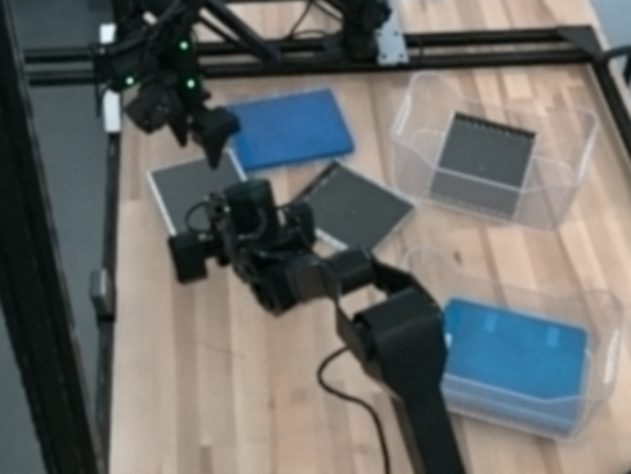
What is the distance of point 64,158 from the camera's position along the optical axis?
2.623m

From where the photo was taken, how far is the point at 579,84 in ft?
5.681

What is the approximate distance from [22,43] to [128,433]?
1837 mm

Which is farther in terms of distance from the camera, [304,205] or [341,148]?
[341,148]

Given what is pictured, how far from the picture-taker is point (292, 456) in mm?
1297

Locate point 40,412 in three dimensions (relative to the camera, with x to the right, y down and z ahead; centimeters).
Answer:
(-19.2, 12.2, 77.8)

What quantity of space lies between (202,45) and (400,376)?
0.895 m

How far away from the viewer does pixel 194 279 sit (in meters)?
1.367

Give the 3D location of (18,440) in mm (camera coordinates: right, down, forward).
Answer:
(-568, 388, 2137)

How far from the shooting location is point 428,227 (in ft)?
5.021

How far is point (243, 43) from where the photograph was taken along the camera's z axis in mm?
1687

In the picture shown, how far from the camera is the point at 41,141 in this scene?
265.6cm

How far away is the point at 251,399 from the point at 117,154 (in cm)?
45.1

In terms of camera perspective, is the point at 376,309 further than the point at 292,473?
No

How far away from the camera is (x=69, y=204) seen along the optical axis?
99.60 inches

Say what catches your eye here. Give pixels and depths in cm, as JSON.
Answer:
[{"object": "clear plastic bin", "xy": [549, 187], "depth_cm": 145.4}, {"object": "blue jewel case", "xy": [307, 122], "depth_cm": 163.5}]

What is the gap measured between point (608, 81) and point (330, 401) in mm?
715

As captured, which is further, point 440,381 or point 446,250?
point 446,250
